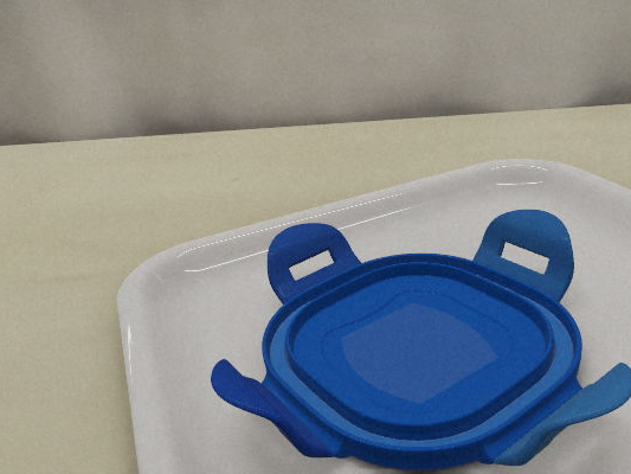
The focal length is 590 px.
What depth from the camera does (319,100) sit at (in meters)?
0.40

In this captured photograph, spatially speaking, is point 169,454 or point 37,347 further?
point 37,347

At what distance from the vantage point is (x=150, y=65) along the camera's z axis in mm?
410

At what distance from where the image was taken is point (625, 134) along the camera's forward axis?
1.025 ft

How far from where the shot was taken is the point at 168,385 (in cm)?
16.4

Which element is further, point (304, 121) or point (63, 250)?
point (304, 121)

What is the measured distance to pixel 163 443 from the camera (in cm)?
14.0

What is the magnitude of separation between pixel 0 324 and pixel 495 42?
309 millimetres

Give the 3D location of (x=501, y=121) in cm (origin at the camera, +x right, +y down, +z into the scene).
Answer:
(11.2, -6.9, 35.6)

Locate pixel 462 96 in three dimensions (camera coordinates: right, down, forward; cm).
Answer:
(9.5, -9.1, 38.5)

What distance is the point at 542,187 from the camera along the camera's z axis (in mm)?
256

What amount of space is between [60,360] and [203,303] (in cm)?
4.9

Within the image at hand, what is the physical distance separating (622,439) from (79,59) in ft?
1.33

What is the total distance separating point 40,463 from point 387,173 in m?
0.21

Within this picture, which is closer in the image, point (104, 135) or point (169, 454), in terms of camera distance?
point (169, 454)

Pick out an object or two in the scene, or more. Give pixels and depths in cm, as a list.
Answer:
- blue lid (442, 392): 15.1 cm

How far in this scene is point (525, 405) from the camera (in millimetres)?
142

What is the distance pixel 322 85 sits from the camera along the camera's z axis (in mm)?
395
